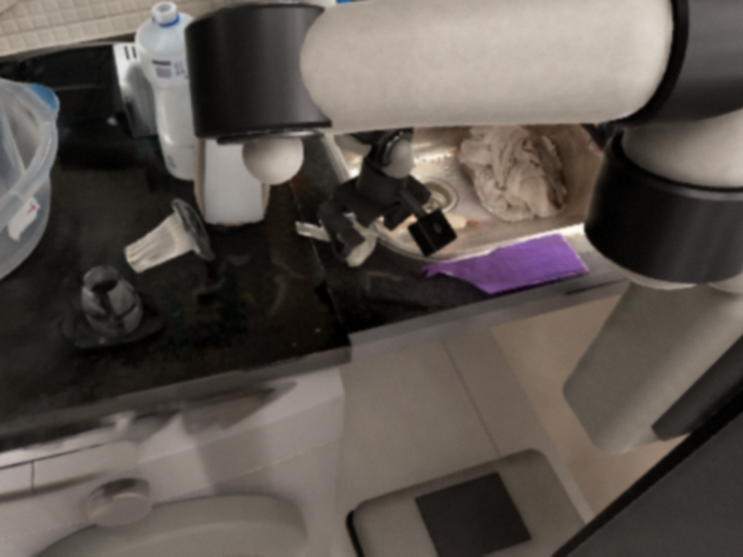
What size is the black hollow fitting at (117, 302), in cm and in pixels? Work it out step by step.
Actual size: about 9.2 cm
Endpoints: (116, 269), (120, 343)
Apparent size = sqrt((120 - 116)^2 + (343 - 269)^2) = 74 px
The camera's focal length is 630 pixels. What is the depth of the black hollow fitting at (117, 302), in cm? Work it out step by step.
Depth = focal length * actual size / apparent size = 630 * 9.2 / 74 = 78.3 cm
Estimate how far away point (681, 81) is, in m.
0.297
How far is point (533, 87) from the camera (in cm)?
30.7
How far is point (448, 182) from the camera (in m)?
1.229
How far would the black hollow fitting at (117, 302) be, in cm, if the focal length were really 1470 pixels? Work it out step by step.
Depth = focal length * actual size / apparent size = 1470 * 9.2 / 74 = 182.8 cm
